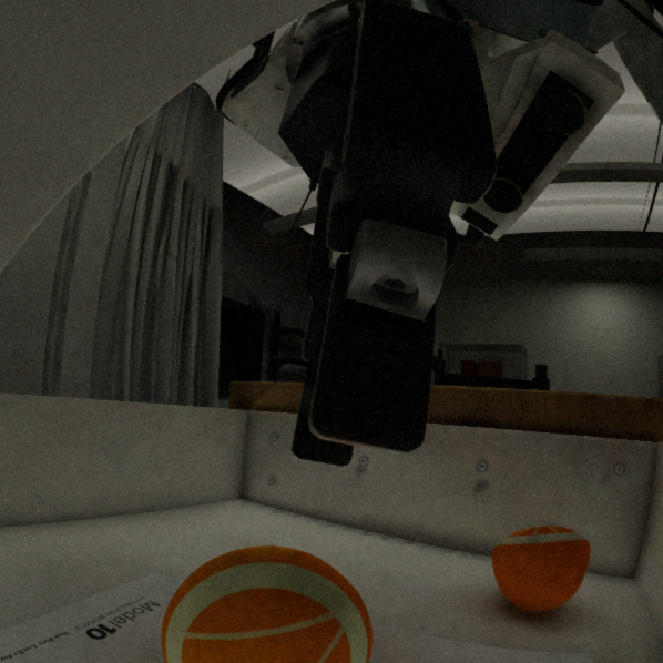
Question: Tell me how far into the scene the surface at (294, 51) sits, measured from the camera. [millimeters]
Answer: 163 mm

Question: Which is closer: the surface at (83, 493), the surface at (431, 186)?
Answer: The surface at (431, 186)

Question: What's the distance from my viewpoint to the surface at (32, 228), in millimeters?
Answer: 71 mm

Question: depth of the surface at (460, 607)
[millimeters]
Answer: 161 mm

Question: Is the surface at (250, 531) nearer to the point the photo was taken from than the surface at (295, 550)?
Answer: Nope

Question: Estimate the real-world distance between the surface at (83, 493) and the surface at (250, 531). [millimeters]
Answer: 131 mm

